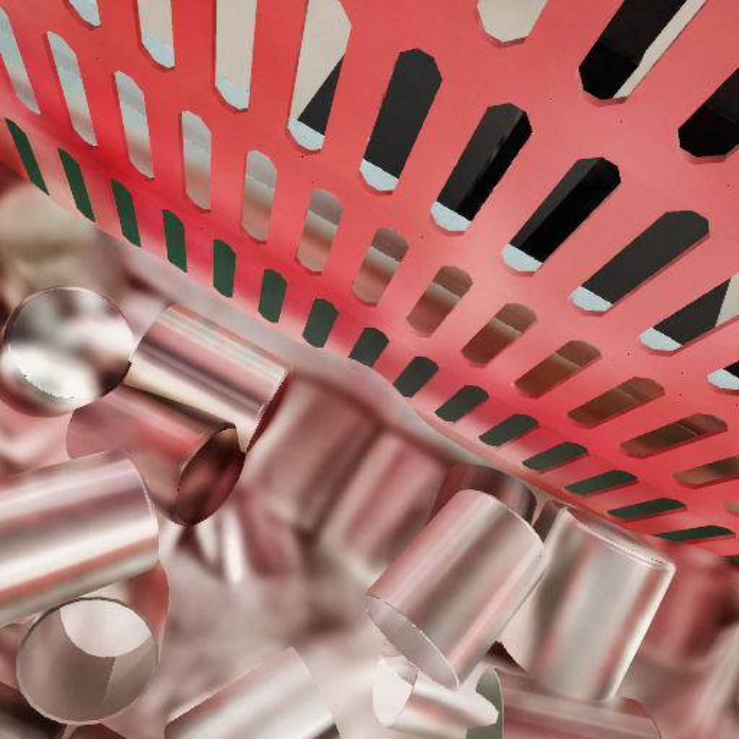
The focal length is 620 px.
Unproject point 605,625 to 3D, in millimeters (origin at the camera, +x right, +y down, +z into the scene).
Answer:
(47, 51, 122)

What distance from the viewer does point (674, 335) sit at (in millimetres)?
797

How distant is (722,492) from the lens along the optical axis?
0.13 meters

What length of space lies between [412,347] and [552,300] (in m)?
0.04

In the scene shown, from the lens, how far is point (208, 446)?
0.13m

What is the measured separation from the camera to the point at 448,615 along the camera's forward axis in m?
0.12

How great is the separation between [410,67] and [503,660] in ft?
2.75

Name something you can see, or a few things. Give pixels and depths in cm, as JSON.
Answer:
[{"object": "metal cap", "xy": [71, 338], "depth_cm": 12.9}, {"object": "red basket", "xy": [507, 77], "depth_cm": 7.6}]

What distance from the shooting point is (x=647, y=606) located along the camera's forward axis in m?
0.12

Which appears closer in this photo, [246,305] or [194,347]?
[194,347]

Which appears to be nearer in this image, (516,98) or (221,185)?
(516,98)

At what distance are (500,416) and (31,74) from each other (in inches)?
4.85

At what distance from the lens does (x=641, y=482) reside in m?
0.15

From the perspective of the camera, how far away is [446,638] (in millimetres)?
114

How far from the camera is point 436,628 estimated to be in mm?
114

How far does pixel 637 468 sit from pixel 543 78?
3.82 inches

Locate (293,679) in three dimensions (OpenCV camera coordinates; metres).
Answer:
(-0.017, 0.069, 0.137)
